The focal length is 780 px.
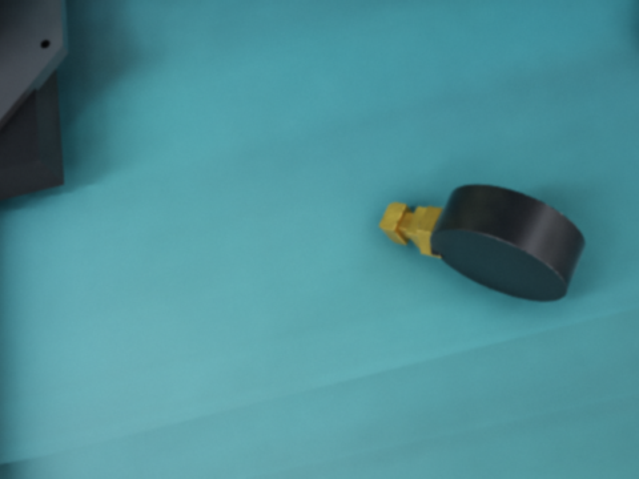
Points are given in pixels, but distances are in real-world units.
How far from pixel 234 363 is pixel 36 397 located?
3.10 inches

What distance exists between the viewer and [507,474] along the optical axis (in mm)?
270

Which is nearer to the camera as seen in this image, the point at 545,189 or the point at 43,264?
the point at 545,189

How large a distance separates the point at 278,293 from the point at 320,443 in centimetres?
6.0

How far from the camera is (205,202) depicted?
0.33 meters

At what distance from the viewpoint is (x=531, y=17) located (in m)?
0.34

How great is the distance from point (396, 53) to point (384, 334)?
126 mm

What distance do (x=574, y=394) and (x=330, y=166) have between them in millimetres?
130

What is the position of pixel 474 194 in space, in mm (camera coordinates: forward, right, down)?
(261, 52, -15)

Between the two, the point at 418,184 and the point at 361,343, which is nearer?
the point at 361,343

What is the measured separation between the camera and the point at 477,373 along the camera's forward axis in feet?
0.93

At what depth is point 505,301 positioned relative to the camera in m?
0.29

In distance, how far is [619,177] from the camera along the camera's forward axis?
30.4cm

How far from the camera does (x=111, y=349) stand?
309 mm

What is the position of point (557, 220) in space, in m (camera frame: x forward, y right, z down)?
(0.253, 0.077, -0.006)

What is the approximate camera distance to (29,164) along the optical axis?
1.017 ft

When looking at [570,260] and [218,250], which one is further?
[218,250]
